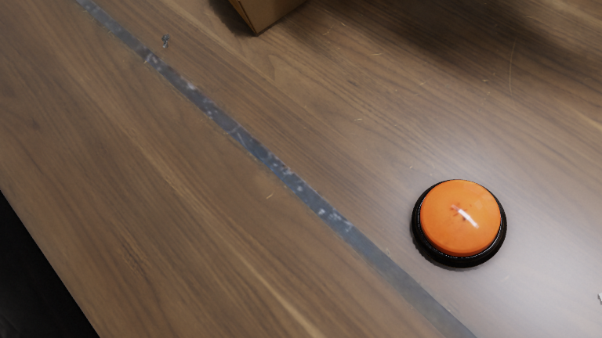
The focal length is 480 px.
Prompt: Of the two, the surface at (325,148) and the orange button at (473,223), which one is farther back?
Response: The surface at (325,148)

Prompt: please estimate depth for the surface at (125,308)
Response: Roughly 20.8 inches

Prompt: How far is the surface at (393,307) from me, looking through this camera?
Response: Roughly 18.3 inches

